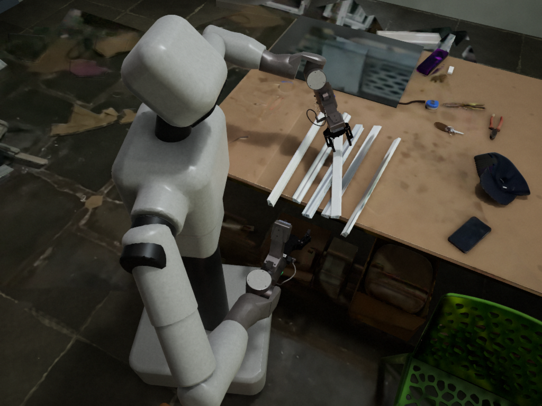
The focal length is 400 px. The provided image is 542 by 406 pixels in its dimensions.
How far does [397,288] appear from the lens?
5.454 feet

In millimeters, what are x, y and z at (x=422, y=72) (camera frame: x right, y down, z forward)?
(680, -587, 1789)

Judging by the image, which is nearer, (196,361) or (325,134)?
(196,361)

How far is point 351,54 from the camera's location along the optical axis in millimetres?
1872

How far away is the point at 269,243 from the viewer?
6.602ft

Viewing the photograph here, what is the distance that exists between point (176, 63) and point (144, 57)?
4.9cm

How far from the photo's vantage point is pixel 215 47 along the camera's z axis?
43.75 inches

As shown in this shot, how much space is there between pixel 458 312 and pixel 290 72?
0.855m

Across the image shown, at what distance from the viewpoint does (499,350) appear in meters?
1.169

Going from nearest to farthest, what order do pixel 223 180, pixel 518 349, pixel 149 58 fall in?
pixel 149 58 → pixel 223 180 → pixel 518 349

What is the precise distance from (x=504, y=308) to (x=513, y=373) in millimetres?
268

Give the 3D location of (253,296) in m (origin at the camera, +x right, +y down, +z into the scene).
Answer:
(-0.044, 0.231, 0.977)

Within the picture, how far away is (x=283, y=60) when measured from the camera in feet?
3.920

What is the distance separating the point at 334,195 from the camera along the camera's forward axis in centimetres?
131.2

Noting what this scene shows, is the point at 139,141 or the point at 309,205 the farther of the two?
the point at 309,205

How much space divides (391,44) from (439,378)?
149.0 centimetres

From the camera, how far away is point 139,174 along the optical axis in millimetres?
755

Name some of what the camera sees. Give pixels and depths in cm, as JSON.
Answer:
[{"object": "dark blue cap", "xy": [502, 170], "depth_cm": 134.3}, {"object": "white profile", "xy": [338, 151], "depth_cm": 143.3}]
